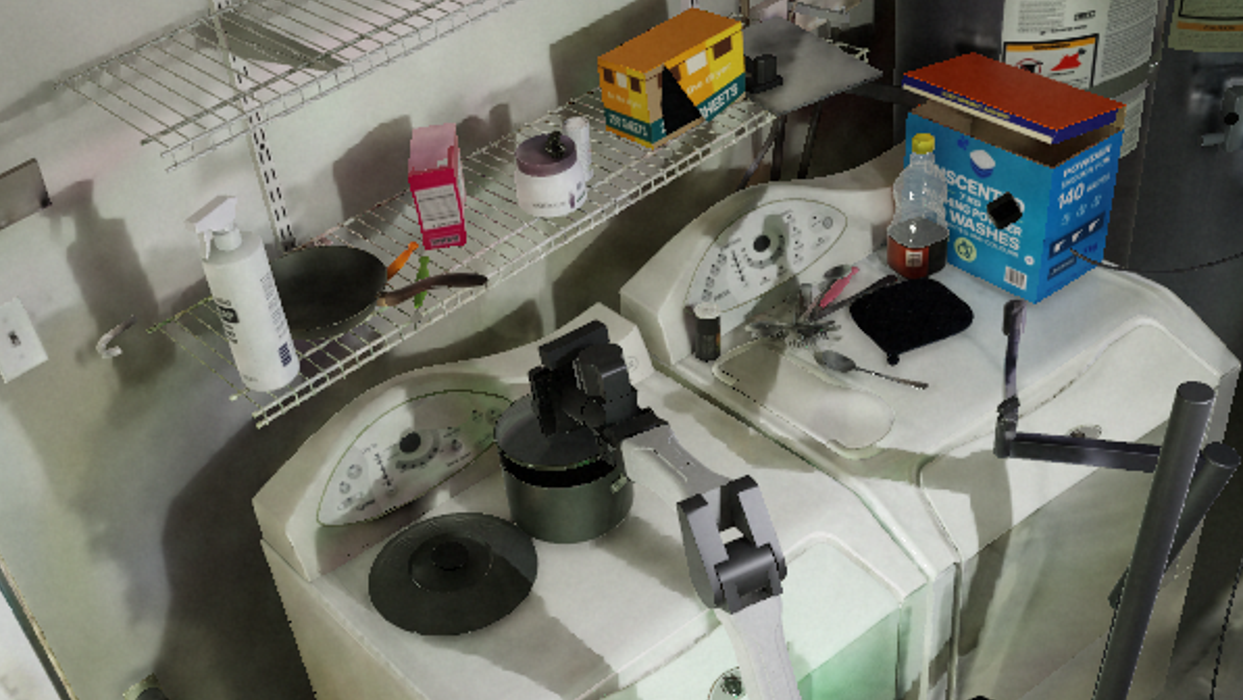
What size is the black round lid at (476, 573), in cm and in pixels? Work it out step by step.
Actual size ≈ 24.4 cm
Endpoints: (369, 573), (536, 573)
Size in pixels = 536 - 369 = 167 px
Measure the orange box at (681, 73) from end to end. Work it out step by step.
Actual size ≈ 24.1 cm
Endpoints: (603, 115), (742, 42)
Size in pixels = sqrt((742 - 603)^2 + (115 - 42)^2) = 157 px
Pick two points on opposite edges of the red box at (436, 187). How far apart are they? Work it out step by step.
Actual size ≈ 18.2 cm
Endpoints: (428, 127), (445, 247)
Size in pixels = sqrt((445 - 428)^2 + (247 - 127)^2) = 121 px
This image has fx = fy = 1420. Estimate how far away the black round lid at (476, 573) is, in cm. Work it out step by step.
Distance = focal length * actual size / size in pixels = 1420 * 24.4 / 167 = 207.5 cm
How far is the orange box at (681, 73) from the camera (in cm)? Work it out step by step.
Distance = focal length * actual size / size in pixels = 1420 * 24.1 / 157 = 218.0 cm
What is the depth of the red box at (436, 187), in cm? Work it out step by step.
Distance = focal length * actual size / size in pixels = 1420 * 18.2 / 121 = 213.6 cm
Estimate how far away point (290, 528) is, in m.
2.029
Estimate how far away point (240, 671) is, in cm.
253.0
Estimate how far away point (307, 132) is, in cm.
211.3
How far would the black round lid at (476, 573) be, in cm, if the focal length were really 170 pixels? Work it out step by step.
Distance = focal length * actual size / size in pixels = 170 * 24.4 / 167 = 24.8 cm
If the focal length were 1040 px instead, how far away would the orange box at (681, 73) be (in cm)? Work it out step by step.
Distance = focal length * actual size / size in pixels = 1040 * 24.1 / 157 = 159.6 cm
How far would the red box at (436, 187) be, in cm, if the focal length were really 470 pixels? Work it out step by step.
Distance = focal length * actual size / size in pixels = 470 * 18.2 / 121 = 70.7 cm
